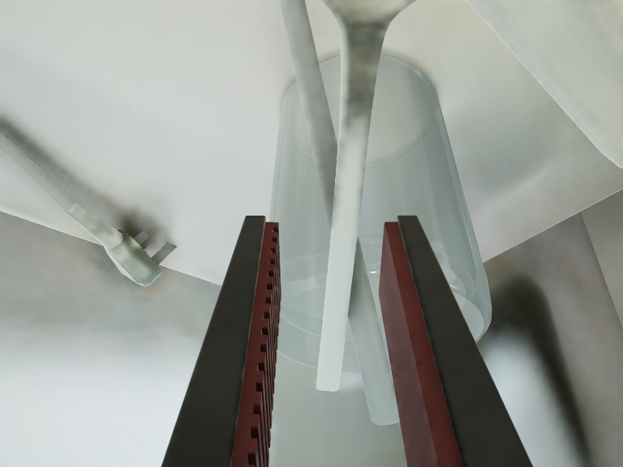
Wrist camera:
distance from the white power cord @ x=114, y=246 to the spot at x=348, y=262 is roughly 9 inches
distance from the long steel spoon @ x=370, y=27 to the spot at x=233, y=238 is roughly 10 inches
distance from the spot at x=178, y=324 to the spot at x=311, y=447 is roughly 5 inches
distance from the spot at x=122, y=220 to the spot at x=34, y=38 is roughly 5 inches
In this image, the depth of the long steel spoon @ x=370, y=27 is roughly 3 inches.
